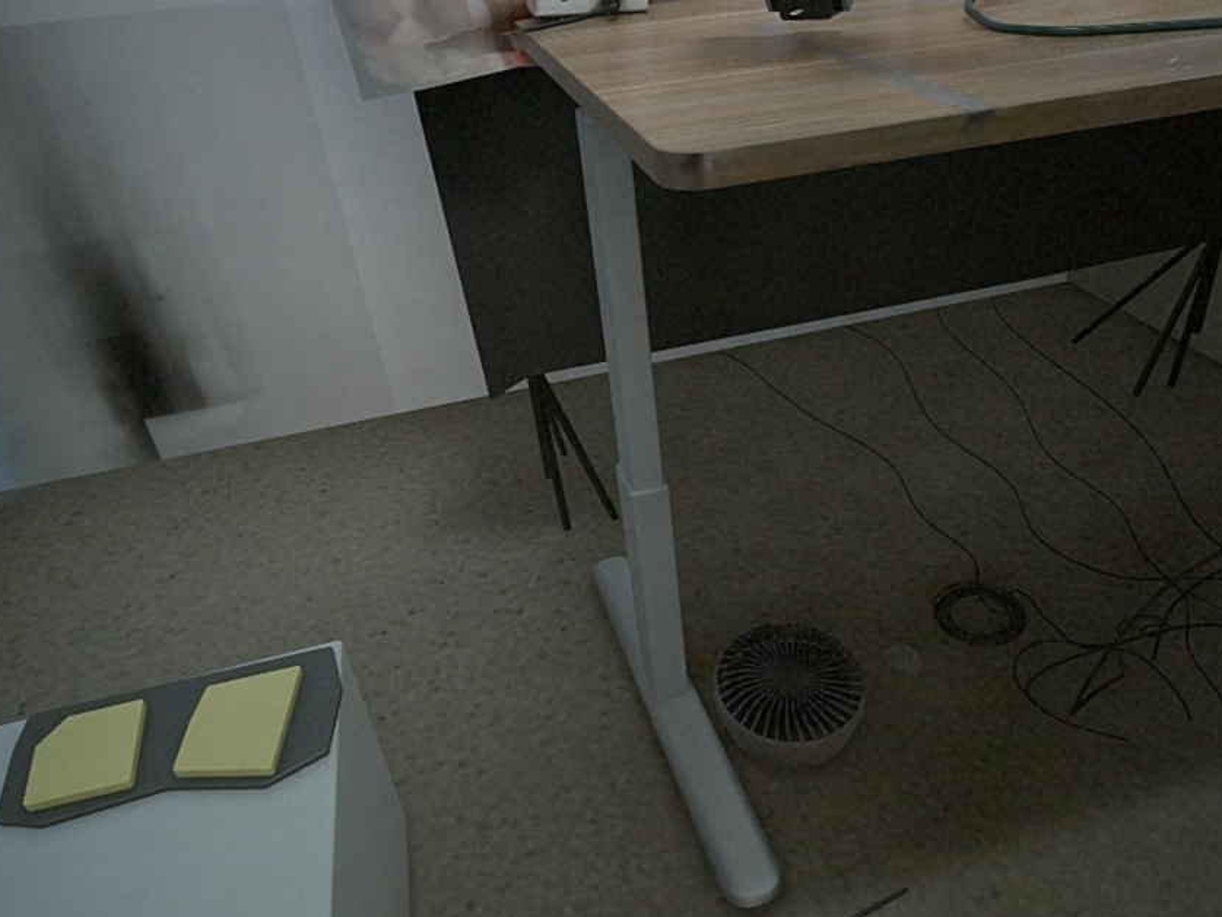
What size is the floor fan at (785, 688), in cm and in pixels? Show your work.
True size: about 20.9 cm
Opposite edges: (735, 638), (843, 746)
Size in the image = sqrt((843 - 735)^2 + (746 - 638)^2) = 153 px
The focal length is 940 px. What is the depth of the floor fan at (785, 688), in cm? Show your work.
Distance = focal length * true size / size in the image = 940 * 20.9 / 153 = 128.4 cm
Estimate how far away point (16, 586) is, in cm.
171.5
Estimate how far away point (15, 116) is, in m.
1.679
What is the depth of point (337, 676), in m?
0.991
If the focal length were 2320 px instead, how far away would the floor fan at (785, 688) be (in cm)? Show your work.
Distance = focal length * true size / size in the image = 2320 * 20.9 / 153 = 316.9 cm
